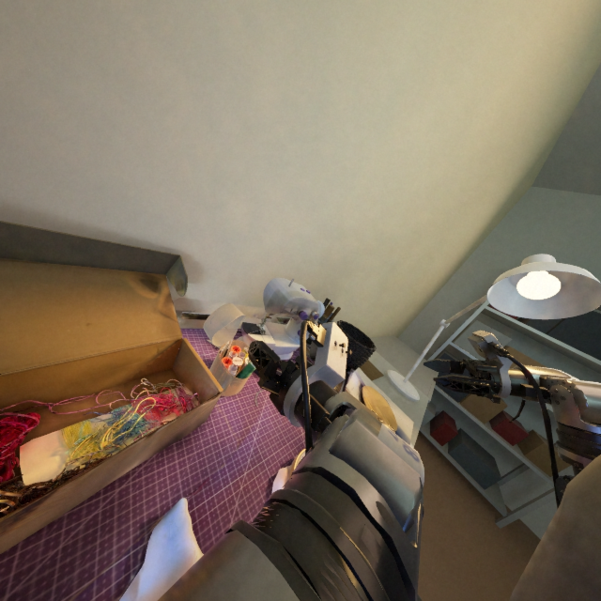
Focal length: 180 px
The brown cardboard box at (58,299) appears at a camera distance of 19.3 cm.
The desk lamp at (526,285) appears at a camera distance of 35.0 cm.
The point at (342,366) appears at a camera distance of 21.3 cm.
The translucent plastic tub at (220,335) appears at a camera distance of 31.9 cm.
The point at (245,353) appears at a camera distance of 33.6 cm.
